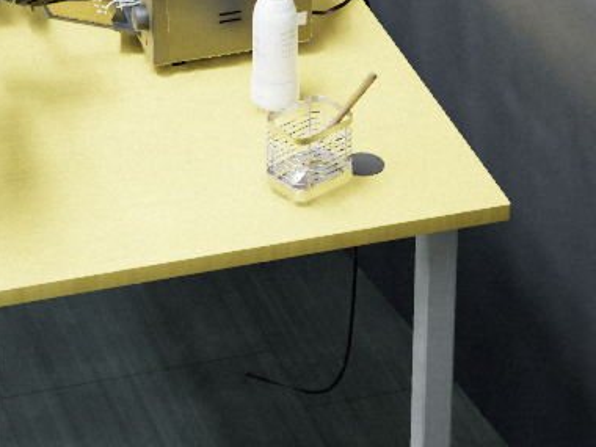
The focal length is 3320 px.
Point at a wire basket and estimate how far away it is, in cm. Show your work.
Location: (320, 182)
Opposite edges: (309, 95), (309, 200)
Apparent size = 200 - 95 = 105 px
True size ≈ 14.1 cm
Depth = focal length * true size / apparent size = 3320 * 14.1 / 105 = 445.8 cm
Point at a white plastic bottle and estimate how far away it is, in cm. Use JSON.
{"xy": [267, 57], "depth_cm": 447.3}
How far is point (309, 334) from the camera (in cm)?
533.7
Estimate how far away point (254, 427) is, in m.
5.12
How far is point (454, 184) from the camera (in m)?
4.33
